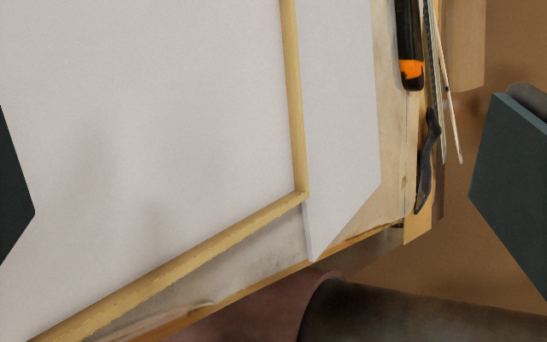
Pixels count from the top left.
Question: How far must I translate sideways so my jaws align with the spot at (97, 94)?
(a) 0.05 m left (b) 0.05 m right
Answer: (a) 0.05 m left

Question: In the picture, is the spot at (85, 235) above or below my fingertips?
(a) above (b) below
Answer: (b) below

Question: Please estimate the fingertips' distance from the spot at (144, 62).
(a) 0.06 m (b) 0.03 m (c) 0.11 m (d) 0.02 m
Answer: (c) 0.11 m

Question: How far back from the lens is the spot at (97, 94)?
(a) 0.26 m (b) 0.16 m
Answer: (b) 0.16 m

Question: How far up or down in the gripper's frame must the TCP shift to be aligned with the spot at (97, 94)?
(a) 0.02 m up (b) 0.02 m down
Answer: (b) 0.02 m down

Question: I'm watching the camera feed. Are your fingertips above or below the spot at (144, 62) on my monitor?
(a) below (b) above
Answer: (a) below

